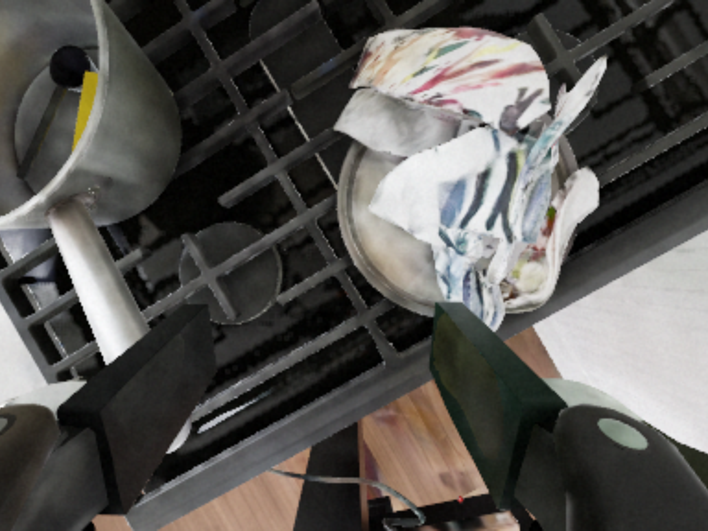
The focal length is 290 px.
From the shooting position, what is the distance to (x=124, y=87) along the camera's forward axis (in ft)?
0.542

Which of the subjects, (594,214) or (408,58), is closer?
(408,58)

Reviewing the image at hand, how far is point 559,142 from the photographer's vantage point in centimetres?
23.8

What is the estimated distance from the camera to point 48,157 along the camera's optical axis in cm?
24.0

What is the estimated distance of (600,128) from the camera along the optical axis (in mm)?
310

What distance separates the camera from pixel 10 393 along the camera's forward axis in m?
0.283

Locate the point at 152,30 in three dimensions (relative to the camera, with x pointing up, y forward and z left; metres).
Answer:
(0.268, 0.313, 0.232)

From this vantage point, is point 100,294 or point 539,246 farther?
point 539,246

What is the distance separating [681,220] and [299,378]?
0.356m

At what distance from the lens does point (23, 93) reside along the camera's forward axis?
0.239 m

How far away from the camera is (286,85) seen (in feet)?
0.924

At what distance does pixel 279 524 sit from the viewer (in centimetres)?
120.0

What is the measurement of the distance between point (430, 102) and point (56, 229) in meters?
0.226

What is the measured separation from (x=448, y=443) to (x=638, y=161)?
1266mm

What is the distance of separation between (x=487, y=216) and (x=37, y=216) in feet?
0.864

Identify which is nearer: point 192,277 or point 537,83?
point 537,83

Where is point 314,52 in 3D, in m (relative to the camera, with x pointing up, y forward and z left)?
(0.211, 0.281, 0.041)
